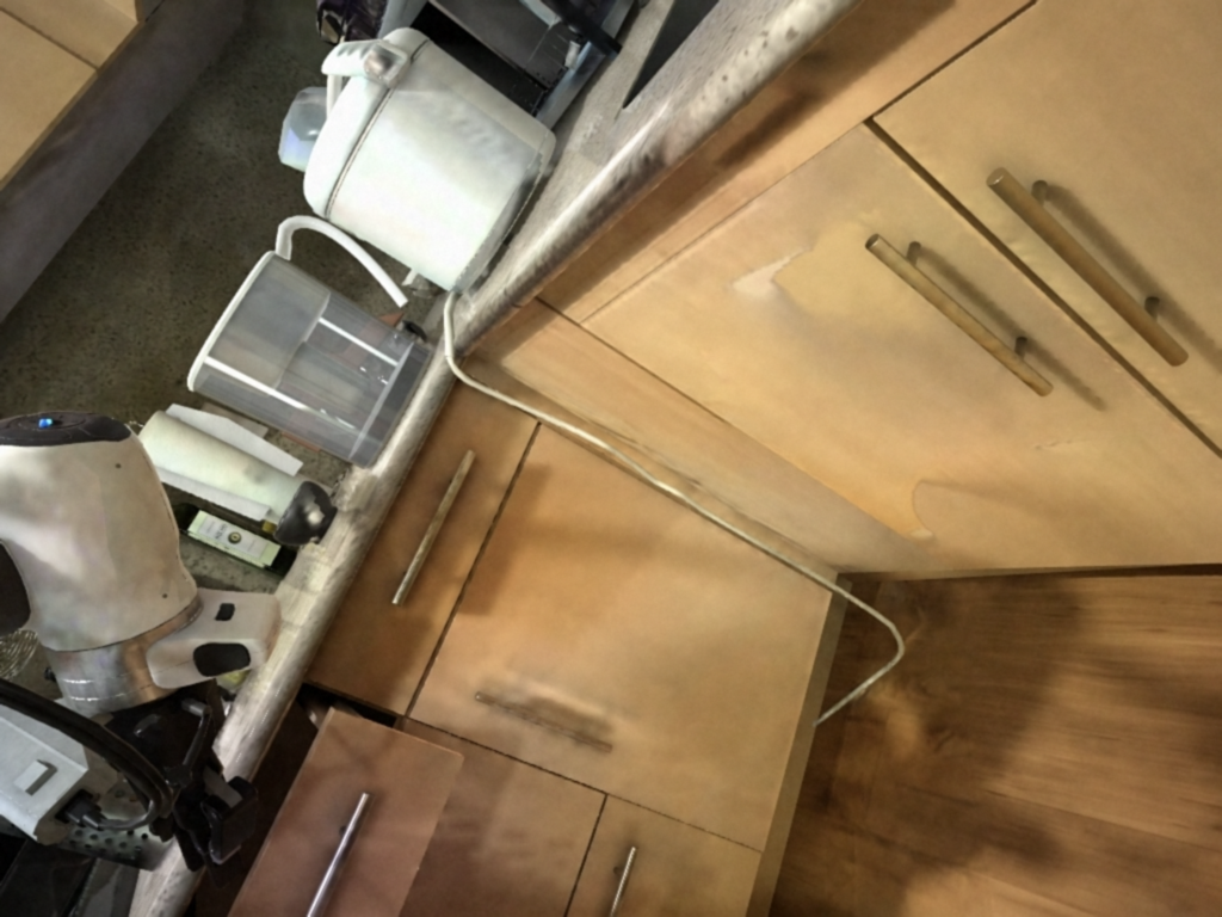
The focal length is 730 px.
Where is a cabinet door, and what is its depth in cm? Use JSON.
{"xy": [711, 659], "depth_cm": 107.8}
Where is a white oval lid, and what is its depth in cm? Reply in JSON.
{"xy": [223, 318], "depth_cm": 88.9}
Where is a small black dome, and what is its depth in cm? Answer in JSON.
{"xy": [306, 503], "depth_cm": 104.4}
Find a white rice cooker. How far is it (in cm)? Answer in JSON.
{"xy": [421, 140], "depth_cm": 83.6}
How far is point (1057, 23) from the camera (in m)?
0.361
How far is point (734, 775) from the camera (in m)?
1.066
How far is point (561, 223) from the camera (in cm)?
65.5
